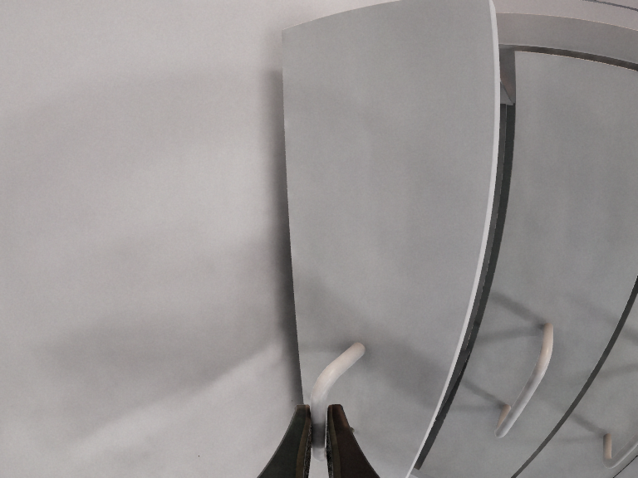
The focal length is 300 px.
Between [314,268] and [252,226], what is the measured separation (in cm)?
3.8

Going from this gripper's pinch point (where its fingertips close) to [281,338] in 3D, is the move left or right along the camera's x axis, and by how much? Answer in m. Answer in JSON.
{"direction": "left", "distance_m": 0.022}

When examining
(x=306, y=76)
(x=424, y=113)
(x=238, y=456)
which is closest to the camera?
(x=424, y=113)

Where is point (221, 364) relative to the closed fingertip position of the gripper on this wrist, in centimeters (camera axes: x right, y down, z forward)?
(-5.0, -1.6, 2.2)

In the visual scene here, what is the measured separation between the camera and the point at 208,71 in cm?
10.1

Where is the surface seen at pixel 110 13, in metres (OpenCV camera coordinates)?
(-0.070, -0.076, 0.063)

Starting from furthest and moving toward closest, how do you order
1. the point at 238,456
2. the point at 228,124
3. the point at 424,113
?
1. the point at 238,456
2. the point at 228,124
3. the point at 424,113

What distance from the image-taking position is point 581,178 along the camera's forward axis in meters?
0.091

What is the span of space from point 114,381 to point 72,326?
0.031 metres

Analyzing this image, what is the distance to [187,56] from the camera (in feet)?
0.301

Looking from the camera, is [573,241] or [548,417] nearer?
[573,241]

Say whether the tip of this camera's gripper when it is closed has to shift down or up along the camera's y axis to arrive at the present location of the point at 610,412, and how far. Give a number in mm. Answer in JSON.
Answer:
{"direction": "down", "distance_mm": 19}

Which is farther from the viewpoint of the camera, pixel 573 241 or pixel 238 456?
pixel 238 456

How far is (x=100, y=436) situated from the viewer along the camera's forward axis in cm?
8.7

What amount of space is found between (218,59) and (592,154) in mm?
159

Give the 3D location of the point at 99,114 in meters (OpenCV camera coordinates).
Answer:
(-0.072, -0.041, 0.074)

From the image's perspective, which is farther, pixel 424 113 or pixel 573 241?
pixel 573 241

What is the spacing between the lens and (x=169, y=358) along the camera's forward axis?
0.374 feet

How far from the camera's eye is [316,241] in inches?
4.55

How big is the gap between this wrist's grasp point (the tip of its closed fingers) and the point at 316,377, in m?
0.029

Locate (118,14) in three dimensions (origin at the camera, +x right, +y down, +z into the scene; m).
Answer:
(-0.068, -0.076, 0.066)

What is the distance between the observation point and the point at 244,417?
0.526 ft

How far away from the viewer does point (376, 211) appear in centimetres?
9.5

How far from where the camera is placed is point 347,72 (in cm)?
8.5

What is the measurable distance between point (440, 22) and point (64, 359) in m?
0.163

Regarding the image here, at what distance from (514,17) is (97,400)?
237 mm

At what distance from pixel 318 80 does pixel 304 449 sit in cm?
12.8
